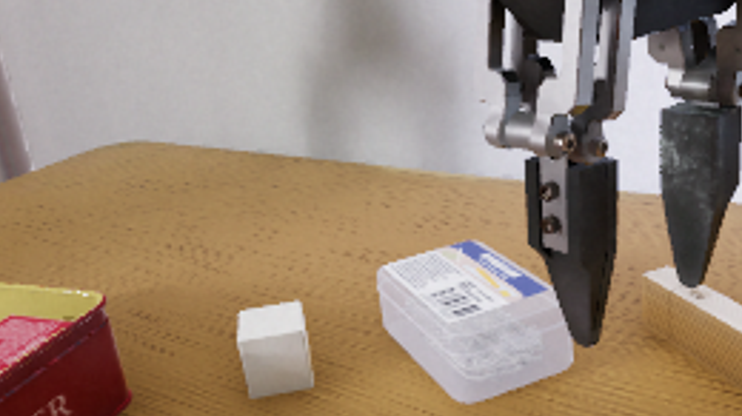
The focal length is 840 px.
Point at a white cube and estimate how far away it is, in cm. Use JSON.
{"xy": [272, 346], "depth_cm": 38.7}
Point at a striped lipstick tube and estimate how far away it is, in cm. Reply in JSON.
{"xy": [709, 314], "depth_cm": 35.5}
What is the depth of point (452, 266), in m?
0.417
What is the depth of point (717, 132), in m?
0.253
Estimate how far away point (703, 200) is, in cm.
26.4
